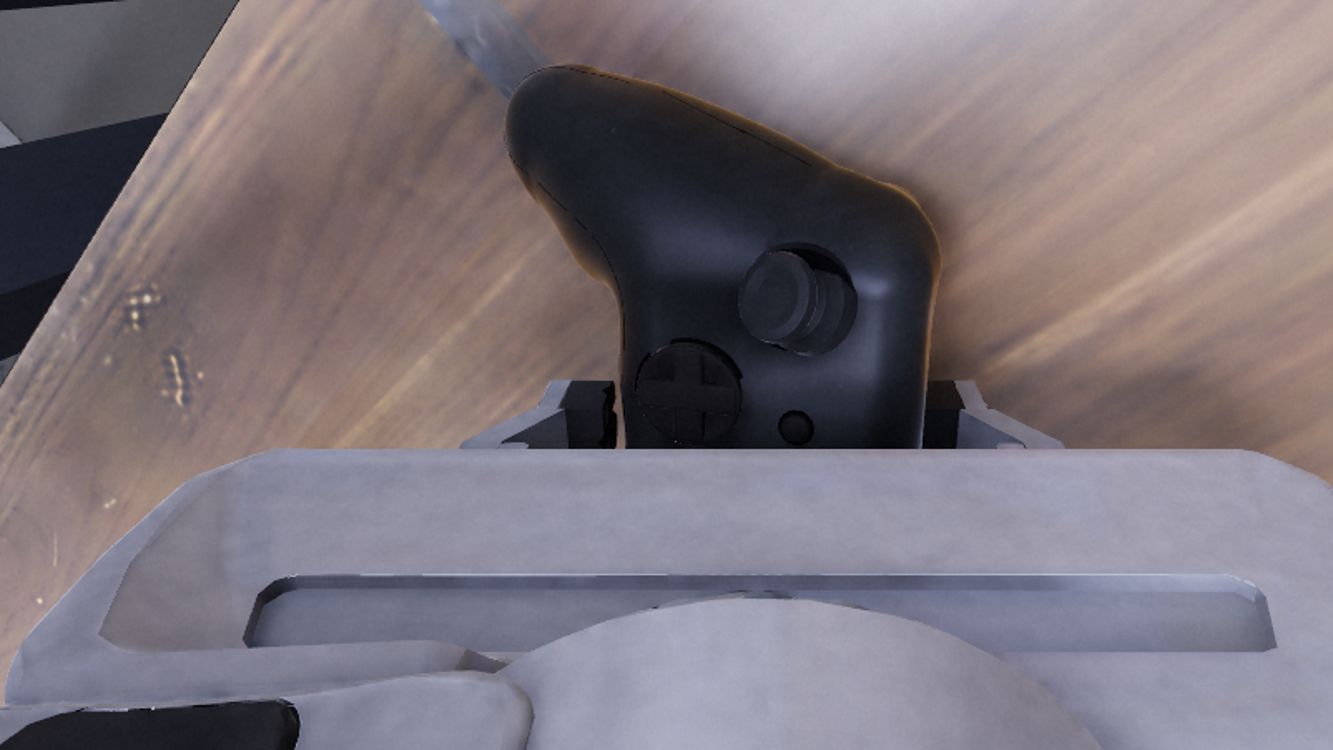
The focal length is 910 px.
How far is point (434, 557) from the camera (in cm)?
13.8
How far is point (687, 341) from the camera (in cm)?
18.7
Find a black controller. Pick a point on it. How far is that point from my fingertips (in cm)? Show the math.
Where the fingertips would meet: pixel (762, 404), depth: about 22.1 cm
Black controller: pixel (645, 190), depth: about 18.0 cm
Ahead = object depth - fingertip depth = 18.0 - 22.1 = -4.1 cm
Right of the fingertips: about -2.3 cm
Down from the fingertips: about -4.6 cm
Total distance = sqrt(ahead^2 + right^2 + down^2) = sqrt((-4.1)^2 + (-2.3)^2 + (-4.6)^2) = 6.6 cm
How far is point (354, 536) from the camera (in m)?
0.143
